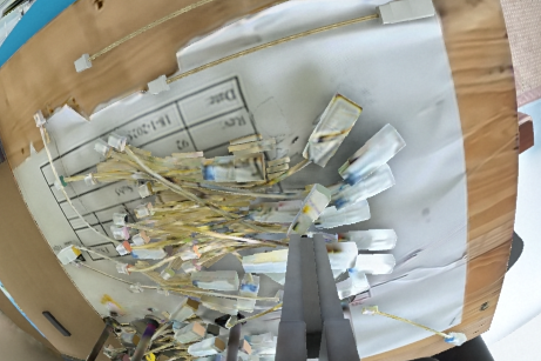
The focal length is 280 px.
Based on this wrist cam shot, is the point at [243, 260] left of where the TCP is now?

Yes.

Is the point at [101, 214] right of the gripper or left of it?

It's left for the point at [101, 214].

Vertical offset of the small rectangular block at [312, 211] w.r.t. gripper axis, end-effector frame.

Just 0.9cm up.

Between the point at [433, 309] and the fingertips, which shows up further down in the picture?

In the picture, the point at [433, 309] appears further down.

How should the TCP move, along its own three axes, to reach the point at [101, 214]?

Shift 13.7cm left, 1.6cm down and 4.2cm forward.

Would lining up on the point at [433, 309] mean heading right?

Yes.

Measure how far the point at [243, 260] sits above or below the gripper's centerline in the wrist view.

2.6cm down.

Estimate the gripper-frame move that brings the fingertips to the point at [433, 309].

Move 11.6cm right, 11.5cm down and 4.4cm forward.

